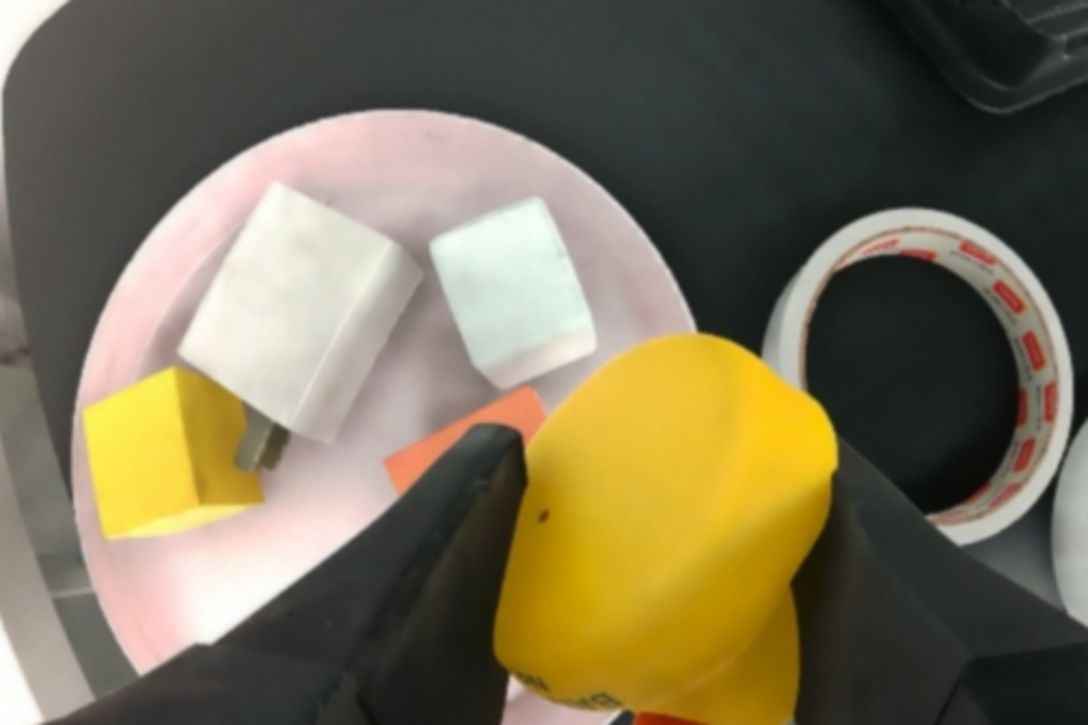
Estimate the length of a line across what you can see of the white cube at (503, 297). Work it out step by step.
True span ≈ 2.7 cm
Endpoints: (455, 317), (573, 270)
Span in the image = √((573 − 455)² + (317 − 270)²) = 127 px
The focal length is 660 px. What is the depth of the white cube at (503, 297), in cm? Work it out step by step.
Depth = focal length × true span ÷ span in the image = 660 × 2.7 ÷ 127 = 14.0 cm
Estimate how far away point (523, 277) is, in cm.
13.6
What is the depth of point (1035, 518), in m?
0.18
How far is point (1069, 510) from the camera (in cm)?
16.8
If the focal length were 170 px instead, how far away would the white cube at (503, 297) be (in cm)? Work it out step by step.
Depth = focal length × true span ÷ span in the image = 170 × 2.7 ÷ 127 = 3.6 cm
